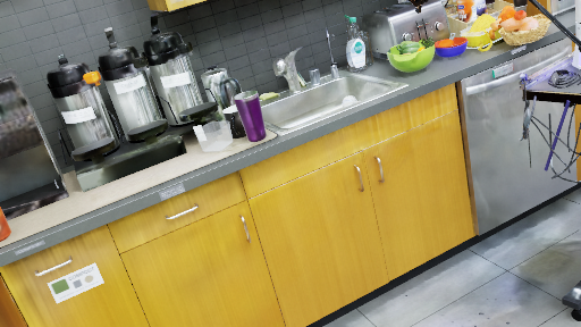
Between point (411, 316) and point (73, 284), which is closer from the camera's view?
point (73, 284)

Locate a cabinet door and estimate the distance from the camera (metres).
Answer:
(328, 248), 2.038 metres

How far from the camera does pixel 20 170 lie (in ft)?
6.036

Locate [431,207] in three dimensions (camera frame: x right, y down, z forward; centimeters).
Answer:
(56.9, 17.6, 220.9)

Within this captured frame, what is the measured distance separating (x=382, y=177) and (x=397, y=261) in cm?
39.9

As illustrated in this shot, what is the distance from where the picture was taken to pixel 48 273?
1620mm

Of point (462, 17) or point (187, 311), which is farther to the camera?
point (462, 17)

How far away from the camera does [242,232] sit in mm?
1865

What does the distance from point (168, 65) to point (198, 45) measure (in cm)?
31.4

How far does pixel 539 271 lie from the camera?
2.223m

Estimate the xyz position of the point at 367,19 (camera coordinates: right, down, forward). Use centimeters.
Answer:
(33.8, -63.4, 242.1)

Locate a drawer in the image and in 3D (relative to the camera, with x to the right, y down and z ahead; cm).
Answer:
[212, 195], at (-25.3, 10.5, 178.4)

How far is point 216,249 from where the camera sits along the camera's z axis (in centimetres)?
183.9

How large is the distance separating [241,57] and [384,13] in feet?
2.098

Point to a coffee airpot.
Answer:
(74, 94)

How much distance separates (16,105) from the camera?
165.4 cm

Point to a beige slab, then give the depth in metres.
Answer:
(74, 203), 1.731 metres

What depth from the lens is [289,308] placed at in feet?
6.669

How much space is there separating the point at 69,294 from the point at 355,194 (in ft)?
3.352

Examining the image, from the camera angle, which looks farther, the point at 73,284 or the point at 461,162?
the point at 461,162

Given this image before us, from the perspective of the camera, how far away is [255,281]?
194.0 centimetres
